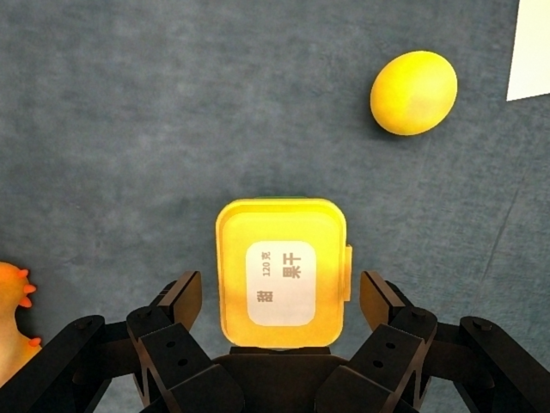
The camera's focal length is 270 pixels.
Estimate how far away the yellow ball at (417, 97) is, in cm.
16.3
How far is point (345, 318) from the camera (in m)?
0.233
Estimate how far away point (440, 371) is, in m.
0.093
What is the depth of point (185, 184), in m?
0.215
